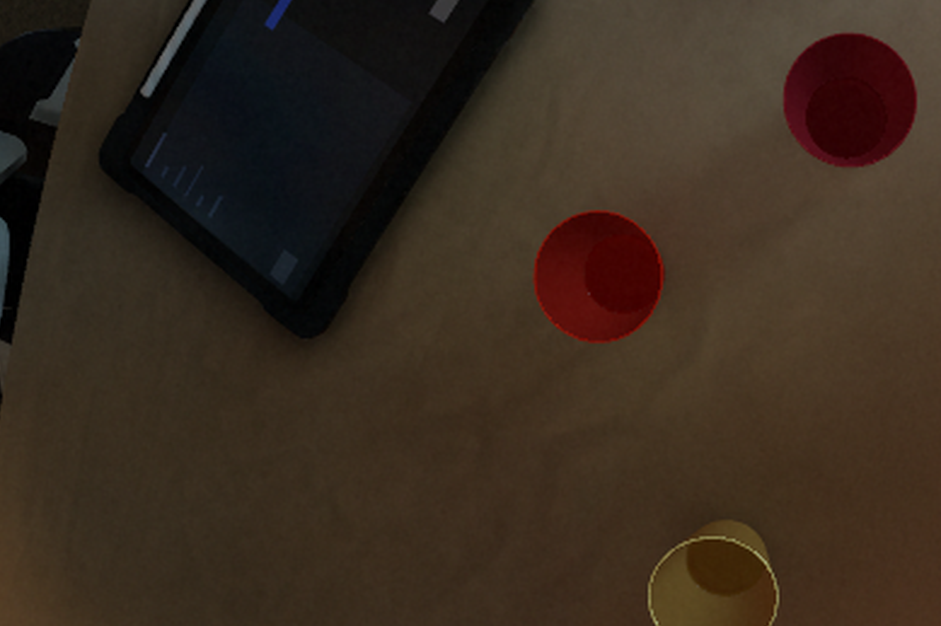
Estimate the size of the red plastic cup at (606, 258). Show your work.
Physical size: about 8.1 cm
Edge pixels: (568, 335), (627, 217)
Apparent size = sqrt((627 - 568)^2 + (335 - 217)^2) = 132 px
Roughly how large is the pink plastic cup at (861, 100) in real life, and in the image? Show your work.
Physical size: about 8.1 cm
Edge pixels: (783, 100), (916, 100)
Apparent size = 916 - 783 = 133 px
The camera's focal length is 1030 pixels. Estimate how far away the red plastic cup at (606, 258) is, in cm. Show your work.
Depth = focal length * physical size / apparent size = 1030 * 8.1 / 132 = 63.2 cm
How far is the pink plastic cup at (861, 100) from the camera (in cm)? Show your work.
Depth = focal length * physical size / apparent size = 1030 * 8.1 / 133 = 62.7 cm
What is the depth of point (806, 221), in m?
0.660
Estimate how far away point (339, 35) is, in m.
0.750
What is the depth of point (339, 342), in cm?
75.0
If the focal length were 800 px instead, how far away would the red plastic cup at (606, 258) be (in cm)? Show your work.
Depth = focal length * physical size / apparent size = 800 * 8.1 / 132 = 49.1 cm
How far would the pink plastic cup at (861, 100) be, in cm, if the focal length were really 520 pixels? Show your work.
Depth = focal length * physical size / apparent size = 520 * 8.1 / 133 = 31.7 cm
